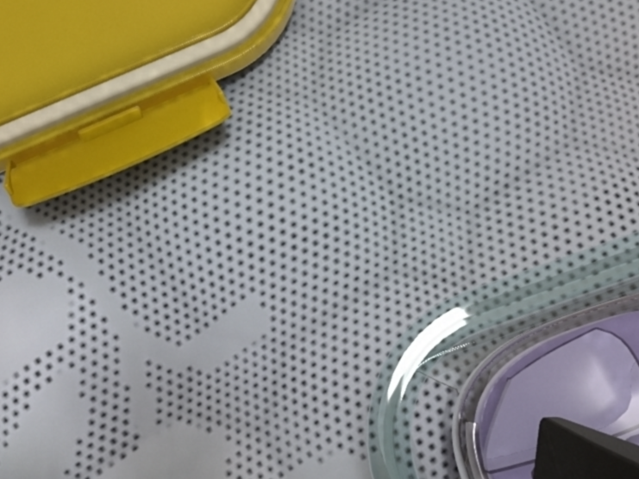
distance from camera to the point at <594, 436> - 92 millimeters
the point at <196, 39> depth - 198 millimeters
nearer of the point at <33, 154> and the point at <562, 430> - The point at <562, 430>
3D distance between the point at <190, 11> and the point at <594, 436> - 165 millimeters
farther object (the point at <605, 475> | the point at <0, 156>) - The point at <0, 156>
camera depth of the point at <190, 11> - 207 millimeters
